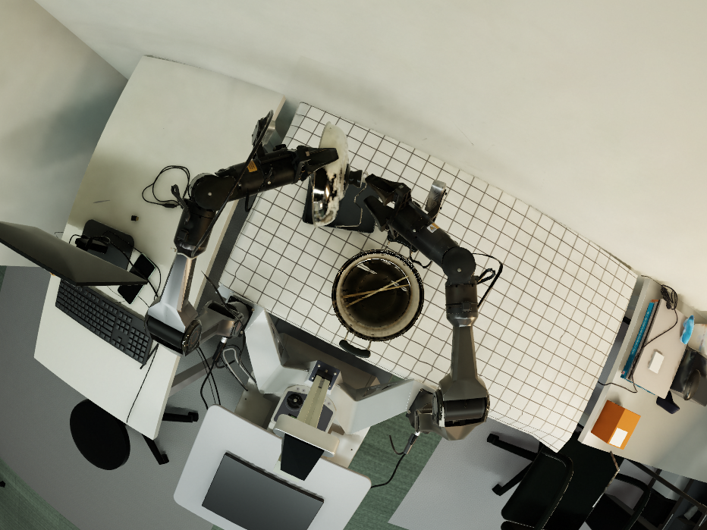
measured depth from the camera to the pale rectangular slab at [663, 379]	37.4 inches
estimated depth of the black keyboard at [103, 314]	41.1 inches
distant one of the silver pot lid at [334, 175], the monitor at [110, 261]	The monitor
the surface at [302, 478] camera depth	18.1 inches
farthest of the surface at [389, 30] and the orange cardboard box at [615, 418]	The orange cardboard box at [615, 418]
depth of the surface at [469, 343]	24.6 inches
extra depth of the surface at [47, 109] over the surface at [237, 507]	7.5 inches
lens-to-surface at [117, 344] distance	41.1 inches
